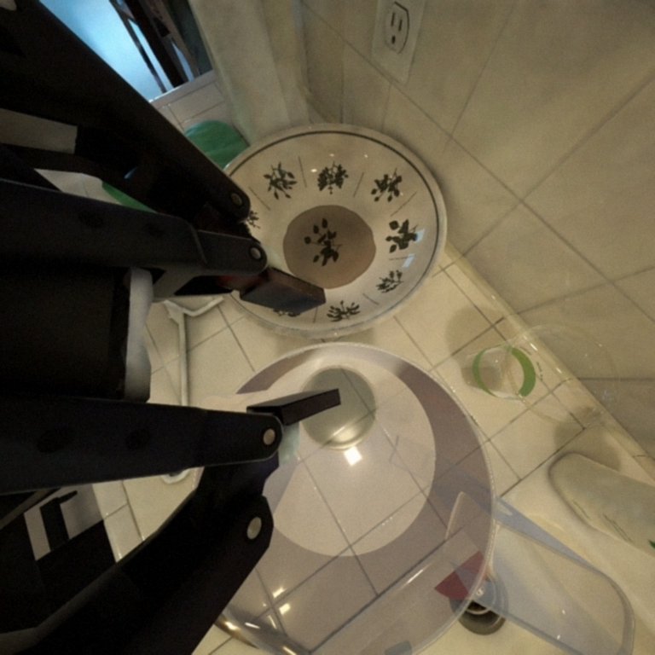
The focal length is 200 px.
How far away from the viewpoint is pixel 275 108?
31.3 cm

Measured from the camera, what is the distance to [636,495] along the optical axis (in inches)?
7.73

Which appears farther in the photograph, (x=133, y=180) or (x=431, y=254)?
(x=431, y=254)

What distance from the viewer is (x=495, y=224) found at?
0.252 meters

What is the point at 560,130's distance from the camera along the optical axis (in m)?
0.169

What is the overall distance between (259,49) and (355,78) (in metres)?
0.138

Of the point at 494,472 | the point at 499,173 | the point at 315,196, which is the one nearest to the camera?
the point at 499,173

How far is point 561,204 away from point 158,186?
31.2 cm

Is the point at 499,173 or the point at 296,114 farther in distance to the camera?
the point at 296,114

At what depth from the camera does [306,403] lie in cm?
7.7

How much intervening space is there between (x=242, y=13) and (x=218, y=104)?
269 millimetres

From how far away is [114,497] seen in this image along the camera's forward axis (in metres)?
0.273

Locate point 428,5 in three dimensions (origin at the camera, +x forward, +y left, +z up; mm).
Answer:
(195, -96, 307)

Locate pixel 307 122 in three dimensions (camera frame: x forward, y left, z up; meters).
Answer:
(0.360, 0.035, 0.361)

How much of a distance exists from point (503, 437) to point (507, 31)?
1.338 feet

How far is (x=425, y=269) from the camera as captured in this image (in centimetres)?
26.0

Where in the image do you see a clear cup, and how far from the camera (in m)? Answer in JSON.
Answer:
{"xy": [538, 377], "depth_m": 0.241}

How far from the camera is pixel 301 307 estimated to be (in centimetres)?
10.7
